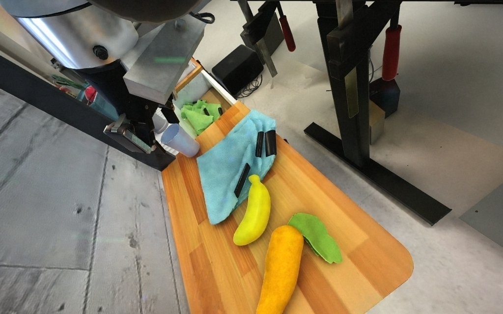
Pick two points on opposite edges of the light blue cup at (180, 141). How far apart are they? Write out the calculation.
Physical size ≈ 4.2 cm
Edge pixels: (176, 150), (186, 131)
Size in pixels = sqrt((186 - 176)^2 + (150 - 131)^2) = 21 px
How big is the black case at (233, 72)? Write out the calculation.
Physical size ≈ 37.2 cm
Edge pixels: (220, 83), (257, 53)
Size in pixels = sqrt((257 - 220)^2 + (83 - 53)^2) = 48 px
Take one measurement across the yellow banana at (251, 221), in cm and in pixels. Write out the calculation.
Physical size ≈ 7.8 cm
Edge pixels: (246, 244), (262, 184)
Size in pixels = sqrt((262 - 246)^2 + (244 - 184)^2) = 62 px
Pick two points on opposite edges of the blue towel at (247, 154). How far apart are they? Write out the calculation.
Physical size ≈ 15.7 cm
Edge pixels: (203, 194), (275, 131)
Size in pixels = sqrt((275 - 203)^2 + (194 - 131)^2) = 96 px
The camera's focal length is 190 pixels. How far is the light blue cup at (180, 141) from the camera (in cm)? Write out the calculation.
Depth = focal length * physical size / size in pixels = 190 * 4.2 / 21 = 38.0 cm
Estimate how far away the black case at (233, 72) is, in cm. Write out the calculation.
Depth = focal length * physical size / size in pixels = 190 * 37.2 / 48 = 147.3 cm
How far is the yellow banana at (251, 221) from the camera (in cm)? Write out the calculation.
Depth = focal length * physical size / size in pixels = 190 * 7.8 / 62 = 23.9 cm
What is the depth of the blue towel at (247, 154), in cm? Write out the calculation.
Depth = focal length * physical size / size in pixels = 190 * 15.7 / 96 = 31.1 cm
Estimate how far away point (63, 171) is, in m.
0.24
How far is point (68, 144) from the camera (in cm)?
27.5
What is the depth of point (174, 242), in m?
0.30
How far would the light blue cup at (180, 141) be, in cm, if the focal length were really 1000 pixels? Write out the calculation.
Depth = focal length * physical size / size in pixels = 1000 * 4.2 / 21 = 200.0 cm
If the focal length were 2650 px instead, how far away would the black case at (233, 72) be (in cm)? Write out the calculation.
Depth = focal length * physical size / size in pixels = 2650 * 37.2 / 48 = 2053.8 cm
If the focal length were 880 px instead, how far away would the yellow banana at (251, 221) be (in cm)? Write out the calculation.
Depth = focal length * physical size / size in pixels = 880 * 7.8 / 62 = 110.7 cm
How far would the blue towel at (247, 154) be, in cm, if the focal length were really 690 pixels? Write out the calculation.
Depth = focal length * physical size / size in pixels = 690 * 15.7 / 96 = 112.8 cm
